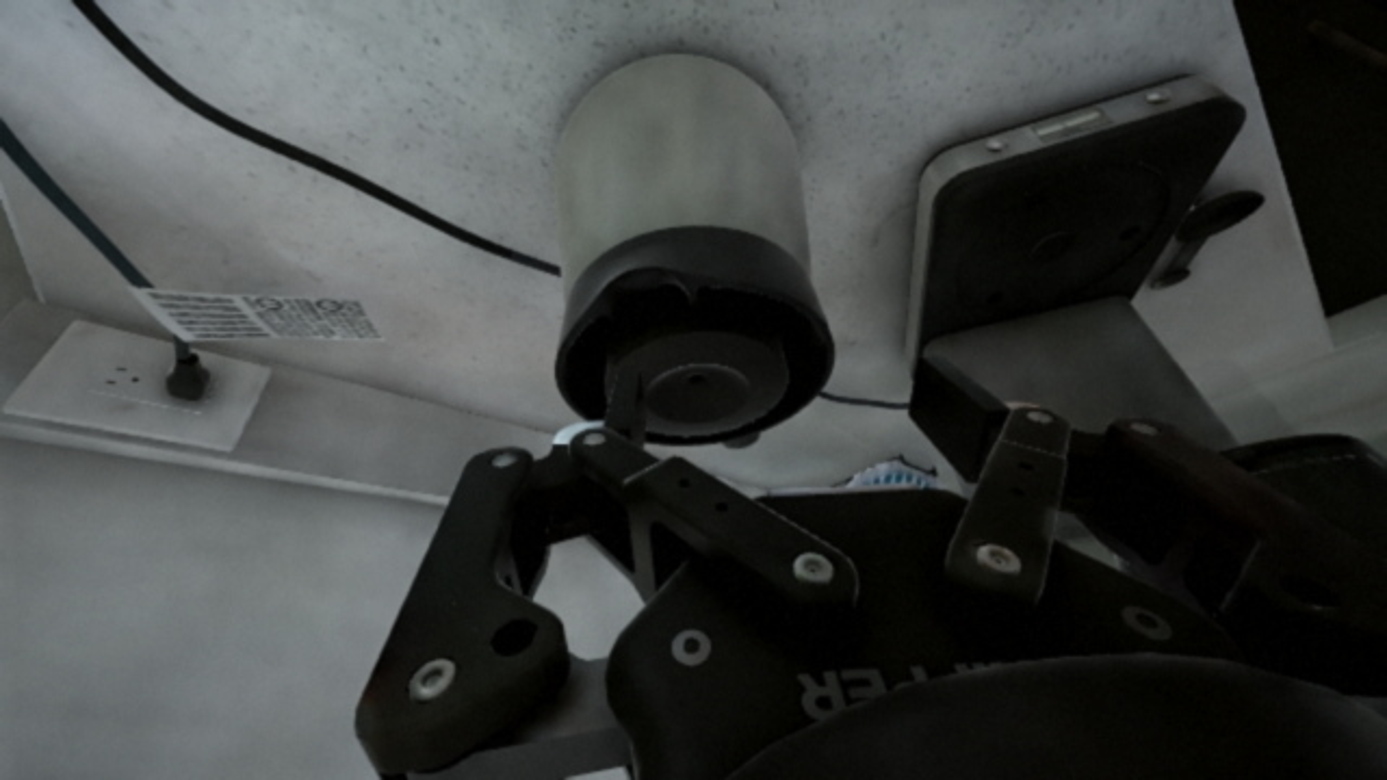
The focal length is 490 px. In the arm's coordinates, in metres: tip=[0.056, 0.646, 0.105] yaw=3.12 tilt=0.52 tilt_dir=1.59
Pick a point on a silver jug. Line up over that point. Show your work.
Silver jug: pixel (631, 183)
Spot straight below the gripper: (754, 288)
Gap right in the picture ≈ -0.046 m
Gap up in the picture ≈ 0.003 m
Picture right, in the arm's axes = (cos(yaw), sin(yaw)) = (cos(3.12), sin(3.12)) = (-1.000, 0.022)
Picture up, in the arm's axes = (-sin(yaw), cos(yaw)) = (-0.022, -1.000)
Move = gap right * picture right + gap up * picture up = -0.046 * (-1.000, 0.022) + 0.003 * (-0.022, -1.000) = (0.046, -0.004) m
Target = tip + move = (0.056, 0.646) + (0.046, -0.004) = (0.102, 0.642) m
Distance to move = sqrt(0.046^2 + (-0.004)^2) = 0.046 m
Lined up before the move (within 0.02 m)? 0.046 >= 0.02, so no
